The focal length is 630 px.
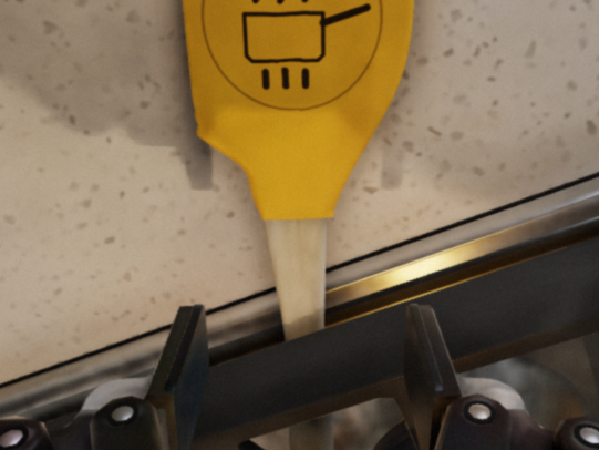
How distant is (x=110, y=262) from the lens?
228 millimetres

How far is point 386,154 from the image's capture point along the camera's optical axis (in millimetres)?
203

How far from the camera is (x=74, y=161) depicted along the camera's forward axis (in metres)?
0.205

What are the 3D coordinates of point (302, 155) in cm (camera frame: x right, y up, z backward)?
(0.1, 2.1, -18.7)

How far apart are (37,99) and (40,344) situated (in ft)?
0.345

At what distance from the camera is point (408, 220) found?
0.711 ft

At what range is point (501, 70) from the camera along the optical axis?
0.186m

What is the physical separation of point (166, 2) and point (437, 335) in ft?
0.382

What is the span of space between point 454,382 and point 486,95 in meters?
0.098

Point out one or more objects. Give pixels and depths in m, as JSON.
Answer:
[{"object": "yellow spatula", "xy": [293, 74], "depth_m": 0.174}]

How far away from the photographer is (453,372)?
5.20 inches

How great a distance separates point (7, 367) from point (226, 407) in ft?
0.341

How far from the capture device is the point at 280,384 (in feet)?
0.685

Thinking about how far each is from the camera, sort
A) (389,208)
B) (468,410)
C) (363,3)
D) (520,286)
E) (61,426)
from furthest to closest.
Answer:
(61,426)
(389,208)
(520,286)
(363,3)
(468,410)

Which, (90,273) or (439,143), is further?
(90,273)

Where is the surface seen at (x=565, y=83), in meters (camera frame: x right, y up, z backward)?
(0.081, 0.043, -0.188)

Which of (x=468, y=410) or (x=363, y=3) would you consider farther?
(x=363, y=3)

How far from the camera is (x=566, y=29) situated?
7.05 inches
